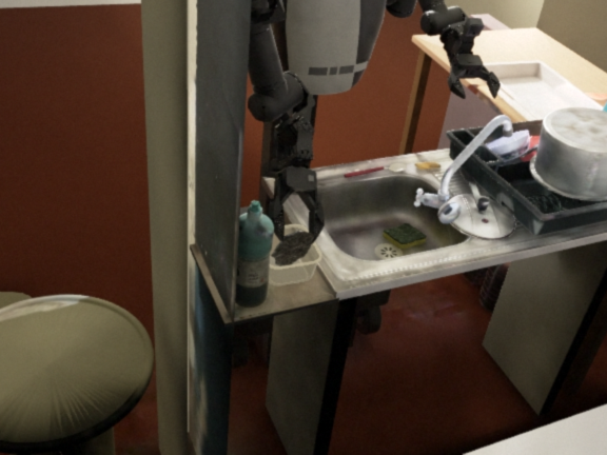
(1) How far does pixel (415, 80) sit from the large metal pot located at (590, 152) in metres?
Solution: 1.41 m.
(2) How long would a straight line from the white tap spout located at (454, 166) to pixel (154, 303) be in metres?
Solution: 0.83 m.
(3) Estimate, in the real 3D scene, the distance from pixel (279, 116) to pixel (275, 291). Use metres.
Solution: 0.40 m.
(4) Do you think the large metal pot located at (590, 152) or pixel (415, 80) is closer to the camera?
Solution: The large metal pot located at (590, 152).
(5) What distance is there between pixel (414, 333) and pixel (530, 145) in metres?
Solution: 0.90 m.
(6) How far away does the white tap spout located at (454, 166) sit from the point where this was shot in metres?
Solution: 1.57 m.
